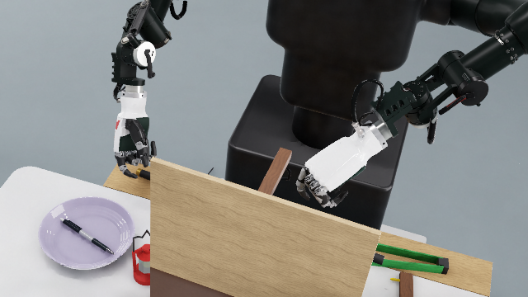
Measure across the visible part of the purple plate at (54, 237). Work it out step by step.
True span ≈ 19.8 cm
Edge pixels: (37, 233), (135, 233)
Apparent span = 135 − 37 = 98 px
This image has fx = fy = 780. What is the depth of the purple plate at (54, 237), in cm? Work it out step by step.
Distance = focal length × true span ÷ apparent span = 780 × 19.8 ÷ 98 = 157.6 cm
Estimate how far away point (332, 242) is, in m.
1.263
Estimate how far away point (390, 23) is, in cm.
152.9
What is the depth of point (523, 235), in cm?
277.4
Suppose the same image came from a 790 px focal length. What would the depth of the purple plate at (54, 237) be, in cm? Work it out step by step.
Distance = focal length × true span ÷ apparent span = 790 × 19.8 ÷ 98 = 159.6 cm
